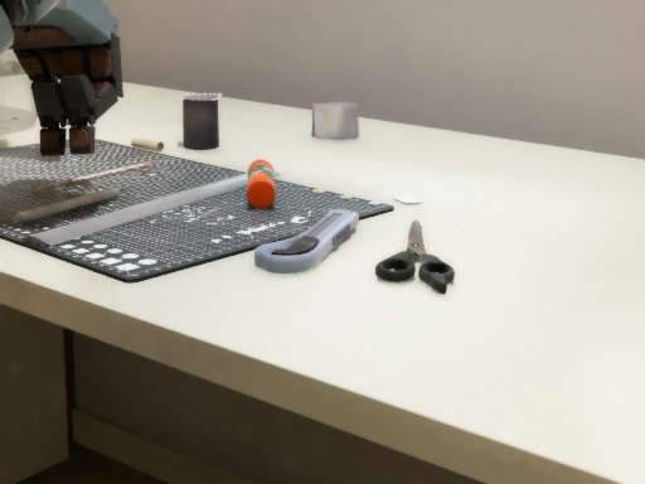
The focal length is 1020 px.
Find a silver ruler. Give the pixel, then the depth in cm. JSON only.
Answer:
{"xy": [129, 212], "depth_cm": 84.4}

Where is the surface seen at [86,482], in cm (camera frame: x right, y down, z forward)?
(-43.3, 44.0, 187.1)

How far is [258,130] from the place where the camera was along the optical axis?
128.3 cm

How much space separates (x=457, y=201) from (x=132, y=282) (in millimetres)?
368

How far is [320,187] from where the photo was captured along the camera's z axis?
0.990 meters

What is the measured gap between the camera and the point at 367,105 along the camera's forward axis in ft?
4.782

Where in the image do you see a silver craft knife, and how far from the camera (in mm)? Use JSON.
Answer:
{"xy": [108, 194], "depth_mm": 900}

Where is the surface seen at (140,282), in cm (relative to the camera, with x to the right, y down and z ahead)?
(-12.4, 2.8, 69.7)

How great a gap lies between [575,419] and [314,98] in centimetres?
105.1

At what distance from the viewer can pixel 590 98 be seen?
1261mm

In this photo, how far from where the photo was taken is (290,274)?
2.379 feet

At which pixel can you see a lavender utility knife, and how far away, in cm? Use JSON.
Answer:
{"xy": [326, 232], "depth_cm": 78.4}

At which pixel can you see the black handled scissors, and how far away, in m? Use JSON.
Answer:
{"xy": [432, 280], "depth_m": 0.697}

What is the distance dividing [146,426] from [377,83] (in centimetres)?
82.9

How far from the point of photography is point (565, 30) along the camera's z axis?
4.142ft

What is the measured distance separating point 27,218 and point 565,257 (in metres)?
0.426

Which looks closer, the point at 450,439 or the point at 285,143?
the point at 450,439

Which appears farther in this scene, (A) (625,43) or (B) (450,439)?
(A) (625,43)

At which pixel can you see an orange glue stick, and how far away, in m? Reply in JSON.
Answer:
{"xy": [263, 169], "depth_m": 0.924}

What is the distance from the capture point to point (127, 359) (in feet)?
6.188

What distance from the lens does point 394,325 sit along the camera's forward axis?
0.632m

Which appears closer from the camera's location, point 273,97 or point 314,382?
point 314,382

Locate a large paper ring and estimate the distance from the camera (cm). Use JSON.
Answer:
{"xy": [345, 120], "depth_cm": 122.8}
